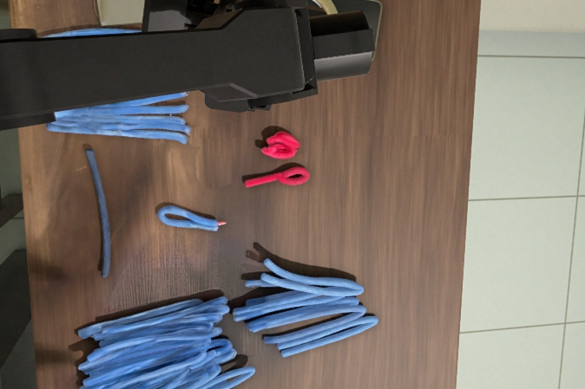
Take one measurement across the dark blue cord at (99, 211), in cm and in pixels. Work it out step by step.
Physical size ~ 15.2 cm
Endpoints: (92, 149), (108, 275)
Size in the image = sqrt((108 - 92)**2 + (275 - 149)**2) = 127 px
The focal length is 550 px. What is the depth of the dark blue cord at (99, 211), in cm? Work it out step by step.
Depth = focal length * physical size / size in the image = 550 * 15.2 / 127 = 65.8 cm
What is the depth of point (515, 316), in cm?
169.3
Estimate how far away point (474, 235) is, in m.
1.616
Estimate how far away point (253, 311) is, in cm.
69.5
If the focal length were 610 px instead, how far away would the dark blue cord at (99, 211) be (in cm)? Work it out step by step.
Depth = focal length * physical size / size in the image = 610 * 15.2 / 127 = 73.0 cm
